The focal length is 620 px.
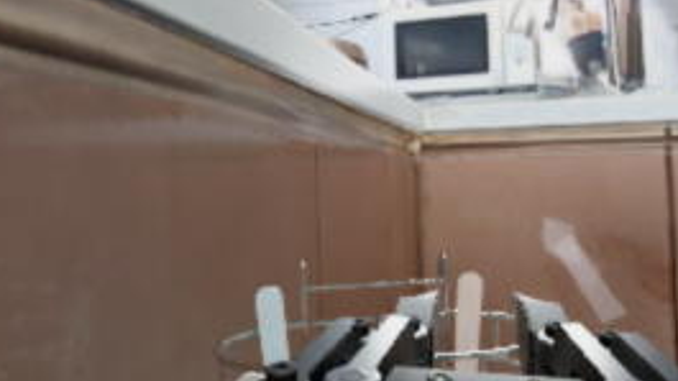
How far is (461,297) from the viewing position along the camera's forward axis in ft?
1.048

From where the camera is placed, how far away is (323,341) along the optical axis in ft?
0.456

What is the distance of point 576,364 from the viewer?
13.3 cm

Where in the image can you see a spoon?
(275, 323)

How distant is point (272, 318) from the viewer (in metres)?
0.315

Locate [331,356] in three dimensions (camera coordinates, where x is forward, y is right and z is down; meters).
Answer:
(0.135, -0.001, 0.035)

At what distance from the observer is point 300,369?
12.5 cm

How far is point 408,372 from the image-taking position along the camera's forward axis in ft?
0.448

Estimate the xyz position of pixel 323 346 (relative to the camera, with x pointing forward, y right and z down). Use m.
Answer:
(0.136, -0.002, 0.033)

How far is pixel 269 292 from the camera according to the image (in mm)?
317

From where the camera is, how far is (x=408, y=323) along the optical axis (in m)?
0.149
